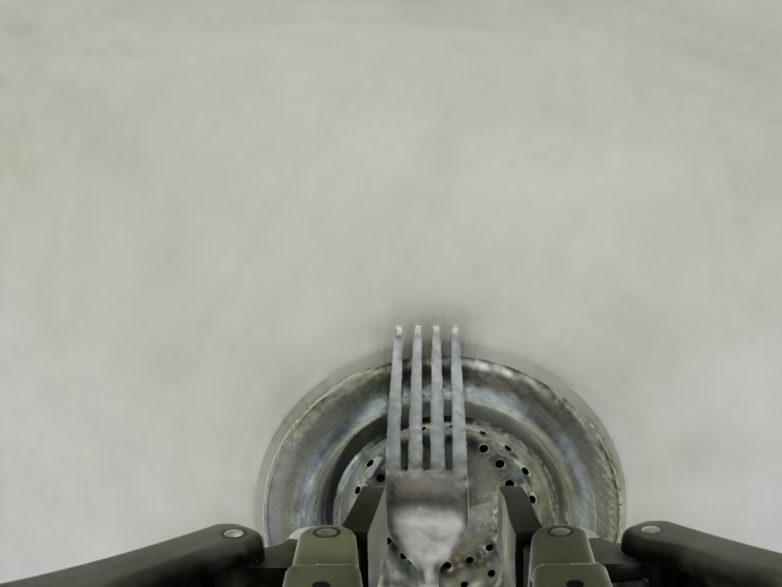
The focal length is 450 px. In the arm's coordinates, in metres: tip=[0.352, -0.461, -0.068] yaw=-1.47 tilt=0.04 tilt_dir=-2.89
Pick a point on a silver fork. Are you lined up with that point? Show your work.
Silver fork: pixel (437, 492)
Where the gripper would land: (442, 510)
Error right in the image ≈ -0.001 m
Error up in the image ≈ 0.006 m
Image right, in the arm's axes = (cos(yaw), sin(yaw)) = (cos(-1.47), sin(-1.47)) = (0.101, -0.995)
Image up, in the arm's axes = (-sin(yaw), cos(yaw)) = (0.995, 0.101)
Move = error right × image right + error up × image up = -0.001 × (0.101, -0.995) + 0.006 × (0.995, 0.101) = (0.006, 0.002) m
New position = tip + move = (0.352, -0.461) + (0.006, 0.002) = (0.358, -0.459) m
Distance to move = √(0.006² + 0.002²) = 0.006 m
Lined up (within 0.02 m)? 0.006 < 0.02, so yes
